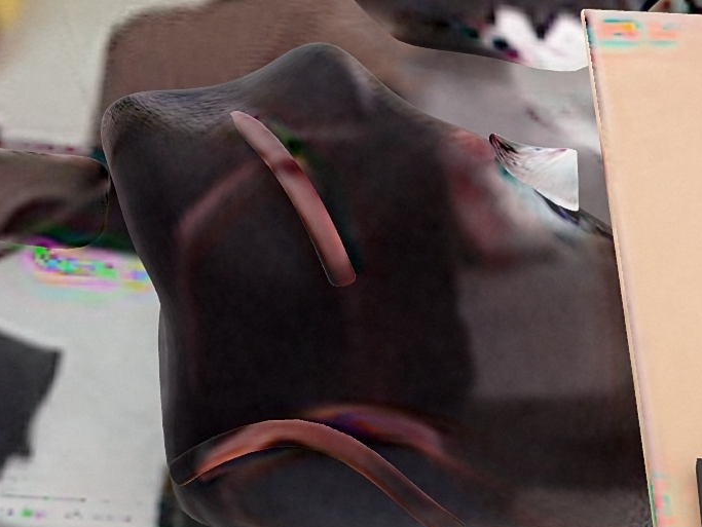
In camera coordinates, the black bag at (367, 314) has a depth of 1041 millimeters.
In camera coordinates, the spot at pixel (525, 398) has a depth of 1062 millimeters.
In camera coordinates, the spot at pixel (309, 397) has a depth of 1050 millimeters.
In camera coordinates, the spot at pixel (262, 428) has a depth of 1023 millimeters.
